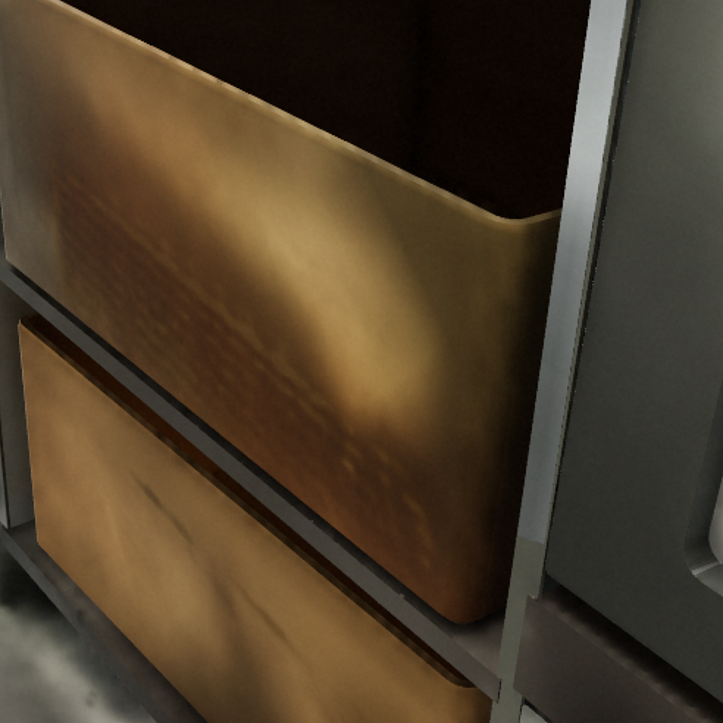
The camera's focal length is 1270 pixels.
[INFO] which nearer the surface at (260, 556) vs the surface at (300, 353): The surface at (300, 353)
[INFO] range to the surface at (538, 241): 12in
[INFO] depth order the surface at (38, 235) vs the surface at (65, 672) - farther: The surface at (65, 672)
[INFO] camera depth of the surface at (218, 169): 15in
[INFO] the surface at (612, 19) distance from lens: 10in
